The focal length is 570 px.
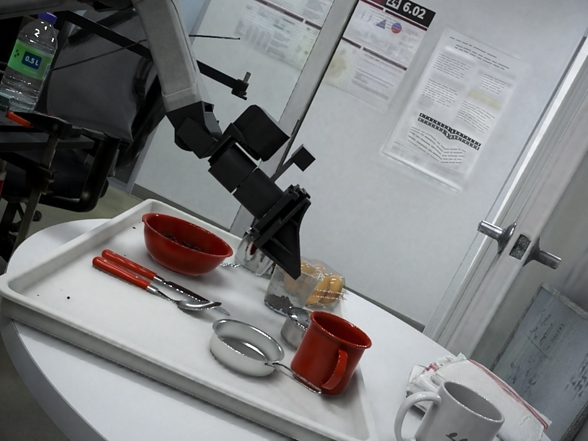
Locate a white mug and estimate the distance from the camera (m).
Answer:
(459, 408), 0.662 m

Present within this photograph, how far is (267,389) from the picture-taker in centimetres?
69.1

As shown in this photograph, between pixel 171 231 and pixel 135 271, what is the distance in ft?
0.590

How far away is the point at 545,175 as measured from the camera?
4.411 ft

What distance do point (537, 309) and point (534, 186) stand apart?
550 mm

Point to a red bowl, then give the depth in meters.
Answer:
[182, 256], 0.897 meters

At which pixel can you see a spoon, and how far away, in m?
(105,266), 0.804 m

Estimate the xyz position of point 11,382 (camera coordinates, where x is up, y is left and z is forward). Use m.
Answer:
(-0.469, 0.816, 1.654)

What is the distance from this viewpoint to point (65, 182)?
204.7 cm

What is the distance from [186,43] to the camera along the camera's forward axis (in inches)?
32.16

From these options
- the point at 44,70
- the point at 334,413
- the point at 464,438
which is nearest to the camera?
the point at 464,438

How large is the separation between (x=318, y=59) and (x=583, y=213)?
110.8cm

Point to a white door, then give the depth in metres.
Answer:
(534, 215), 1.323 metres

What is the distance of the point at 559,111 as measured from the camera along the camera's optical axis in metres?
1.944

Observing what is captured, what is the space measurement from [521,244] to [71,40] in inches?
61.65

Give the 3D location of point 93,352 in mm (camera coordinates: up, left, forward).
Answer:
(-140, 212, 606)

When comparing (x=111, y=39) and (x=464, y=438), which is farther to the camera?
(x=111, y=39)

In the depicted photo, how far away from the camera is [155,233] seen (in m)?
0.899

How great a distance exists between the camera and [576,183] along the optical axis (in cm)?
205.2

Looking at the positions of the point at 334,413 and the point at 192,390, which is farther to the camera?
the point at 334,413

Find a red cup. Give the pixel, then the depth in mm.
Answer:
(335, 358), 730 mm

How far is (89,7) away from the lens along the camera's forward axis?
2.795 ft

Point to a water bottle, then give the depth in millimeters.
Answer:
[33,65], 1032 millimeters
